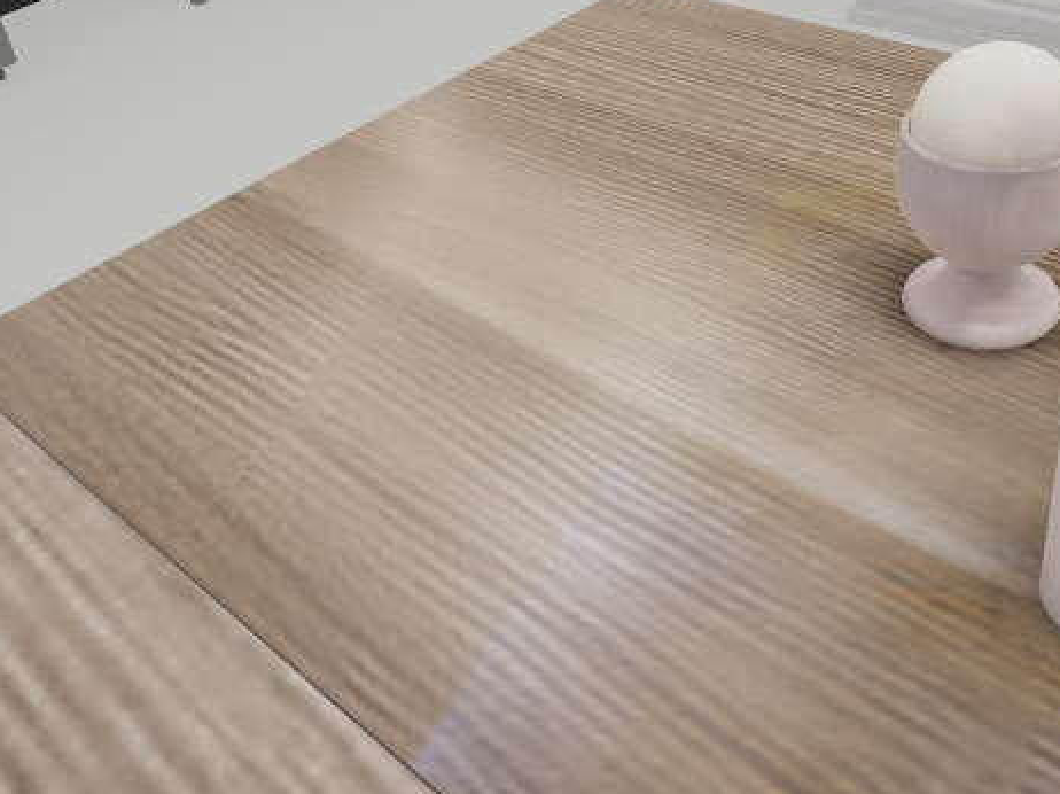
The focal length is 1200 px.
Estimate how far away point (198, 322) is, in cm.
39.9
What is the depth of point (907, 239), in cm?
37.8
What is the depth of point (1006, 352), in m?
0.328
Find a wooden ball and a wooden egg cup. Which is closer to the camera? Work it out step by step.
Wooden ball: at (1040, 104), depth ≈ 29.2 cm
Wooden egg cup: at (955, 294), depth ≈ 33.5 cm
Depths: 29.2 < 33.5
Closer: wooden ball
